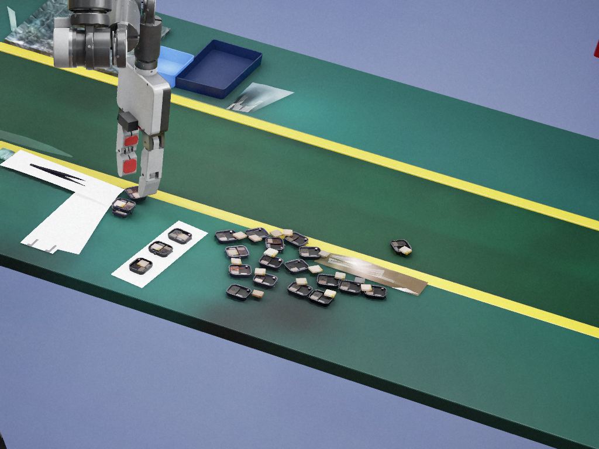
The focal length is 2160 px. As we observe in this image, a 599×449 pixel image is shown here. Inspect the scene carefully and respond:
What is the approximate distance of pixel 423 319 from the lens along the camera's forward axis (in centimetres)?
424.5

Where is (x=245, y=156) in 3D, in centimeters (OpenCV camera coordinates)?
(-11.7, -14.8, 469.8)

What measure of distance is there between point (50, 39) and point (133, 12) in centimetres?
93.4

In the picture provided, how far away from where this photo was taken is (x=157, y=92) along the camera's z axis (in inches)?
169.11

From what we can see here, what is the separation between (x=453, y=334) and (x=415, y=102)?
2.978 feet

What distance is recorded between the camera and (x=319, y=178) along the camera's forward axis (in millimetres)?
4652

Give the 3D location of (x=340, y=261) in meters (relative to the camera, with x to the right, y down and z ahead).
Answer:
(0.083, 0.075, 4.371)

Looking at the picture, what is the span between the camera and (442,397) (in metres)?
4.038

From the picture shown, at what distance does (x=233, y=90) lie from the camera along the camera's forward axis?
4.931 meters

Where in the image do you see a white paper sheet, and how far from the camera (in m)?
(14, 162), 4.568 m

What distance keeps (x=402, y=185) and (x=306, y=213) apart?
0.252m

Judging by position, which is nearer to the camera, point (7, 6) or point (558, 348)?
point (558, 348)

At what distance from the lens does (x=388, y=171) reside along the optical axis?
470.5cm

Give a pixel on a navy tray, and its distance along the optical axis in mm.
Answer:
[220,66], 5010 mm

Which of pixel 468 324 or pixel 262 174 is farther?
pixel 262 174

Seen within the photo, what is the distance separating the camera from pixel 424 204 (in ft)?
15.109

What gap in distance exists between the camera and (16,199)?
4.457 meters

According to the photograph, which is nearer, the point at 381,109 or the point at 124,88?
the point at 124,88

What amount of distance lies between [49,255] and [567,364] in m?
1.043
